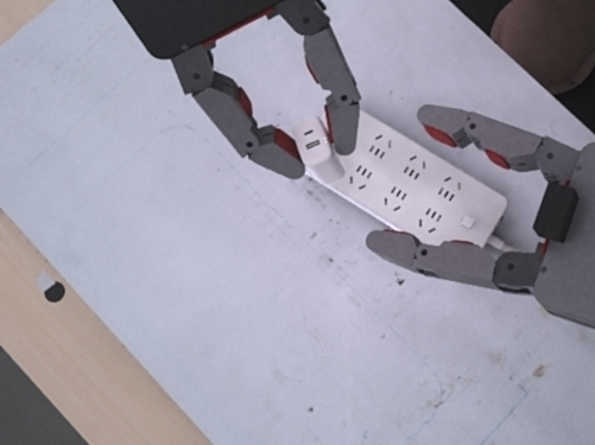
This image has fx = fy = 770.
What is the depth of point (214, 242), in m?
0.808
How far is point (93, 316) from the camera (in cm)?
80.7
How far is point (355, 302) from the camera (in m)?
0.796
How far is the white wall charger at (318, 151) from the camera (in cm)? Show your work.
Real size ≈ 6.7 cm
Opposite edges: (302, 119), (333, 182)
Apparent size = √((333 - 302)² + (182 - 119)²) = 70 px
Distance from the camera = focal length × real size / apparent size = 770 × 6.7 / 70 = 73.7 cm
